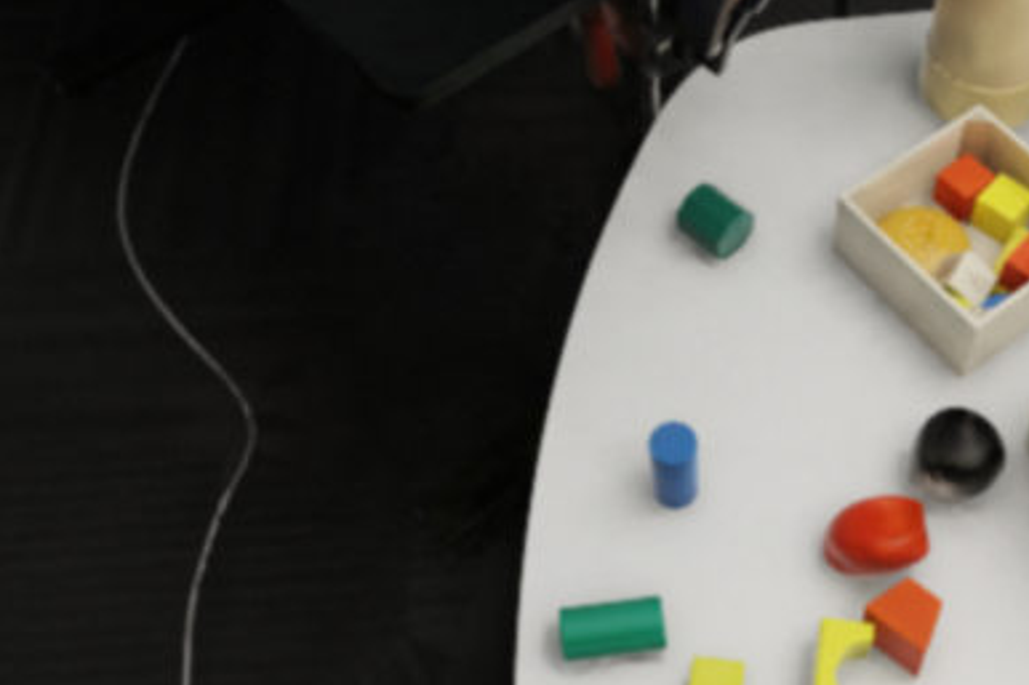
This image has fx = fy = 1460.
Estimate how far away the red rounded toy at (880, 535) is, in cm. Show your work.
True size ≈ 6.5 cm
Edge pixels: (821, 545), (927, 528)
Size in pixels = √((927 − 821)² + (545 − 528)²) = 107 px
Distance from the camera = focal length × true size / size in pixels = 1460 × 6.5 / 107 = 88.7 cm
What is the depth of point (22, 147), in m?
2.018
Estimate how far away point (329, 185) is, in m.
1.963
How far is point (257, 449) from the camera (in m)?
1.725
